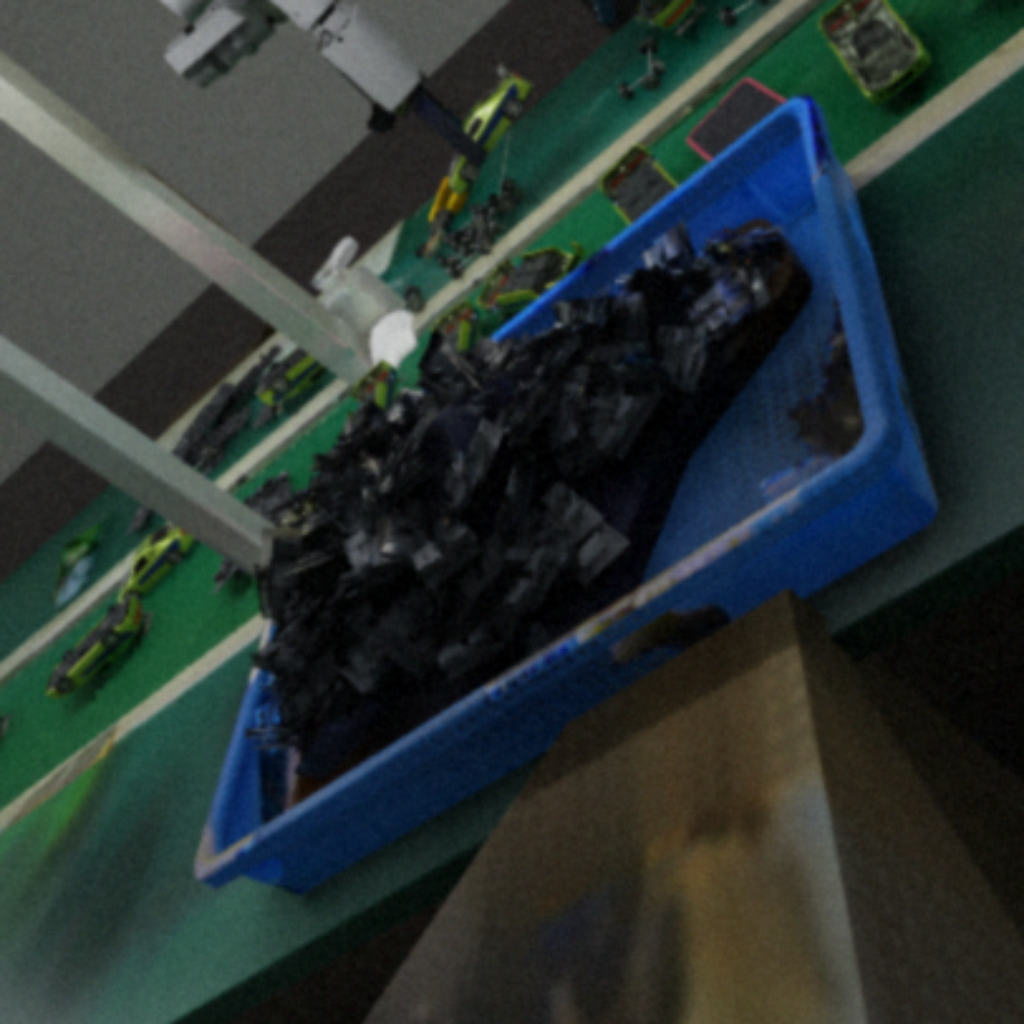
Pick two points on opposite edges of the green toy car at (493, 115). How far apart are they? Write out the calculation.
Physical span ≈ 8.0 cm
Endpoints: (476, 141), (520, 76)
Span in the image = √((520 - 476)² + (141 - 76)²) = 78 px
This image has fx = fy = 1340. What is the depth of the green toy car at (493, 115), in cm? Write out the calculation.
Distance from the camera = focal length × physical span / span in the image = 1340 × 8.0 / 78 = 137.4 cm
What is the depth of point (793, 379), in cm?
85.0
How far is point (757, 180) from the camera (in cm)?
97.7
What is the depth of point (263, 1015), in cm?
223.0
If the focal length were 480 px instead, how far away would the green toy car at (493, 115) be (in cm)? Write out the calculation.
Distance from the camera = focal length × physical span / span in the image = 480 × 8.0 / 78 = 49.2 cm
